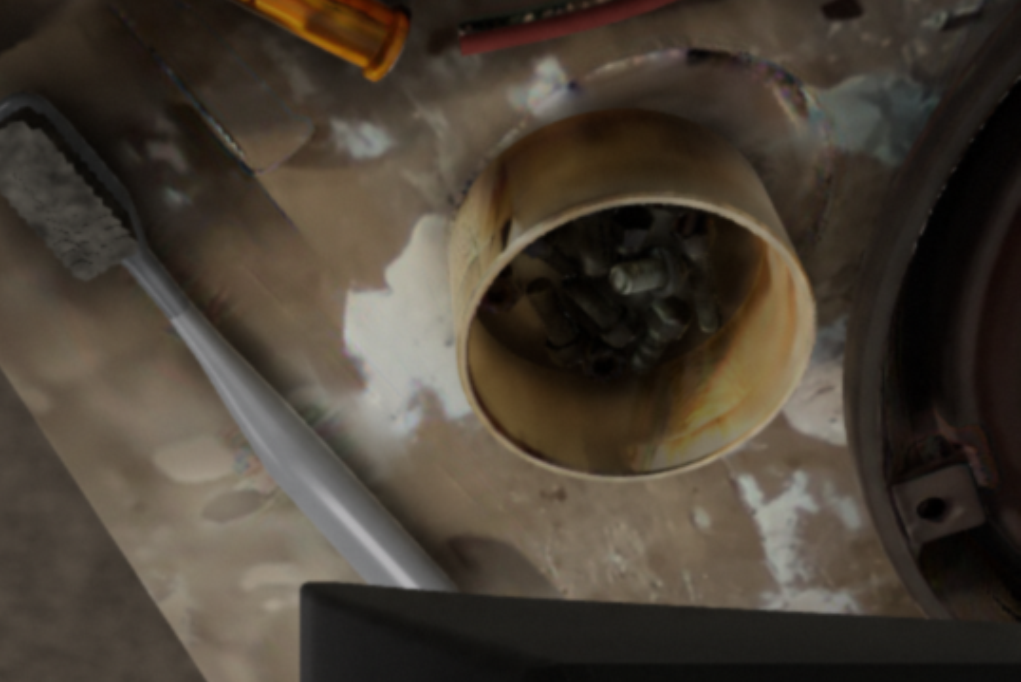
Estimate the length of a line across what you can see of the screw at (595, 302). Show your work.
True size ≈ 1.6 cm
Edges: (570, 277), (631, 338)
Size in pixels = √((631 - 570)² + (338 - 277)²) = 86 px
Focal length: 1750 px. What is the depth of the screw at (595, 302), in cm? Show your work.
Depth = focal length × true size / size in pixels = 1750 × 1.6 / 86 = 32.6 cm
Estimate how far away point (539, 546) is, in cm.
36.2
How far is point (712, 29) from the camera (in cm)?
29.9
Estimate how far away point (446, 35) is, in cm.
29.9
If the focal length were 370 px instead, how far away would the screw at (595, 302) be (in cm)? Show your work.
Depth = focal length × true size / size in pixels = 370 × 1.6 / 86 = 6.9 cm
